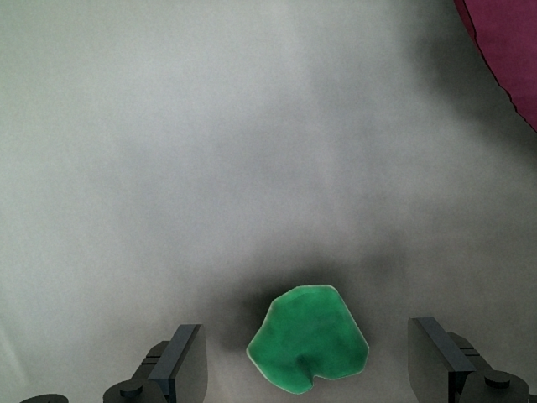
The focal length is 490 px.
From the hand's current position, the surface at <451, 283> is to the right.
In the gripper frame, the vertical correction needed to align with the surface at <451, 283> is 0.6 inches up.
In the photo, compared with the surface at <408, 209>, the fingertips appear lower.
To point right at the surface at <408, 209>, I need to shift 1.4 inches to the right and 1.6 inches up.
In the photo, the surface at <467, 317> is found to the right of the gripper.
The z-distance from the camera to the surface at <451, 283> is 6.6 inches.
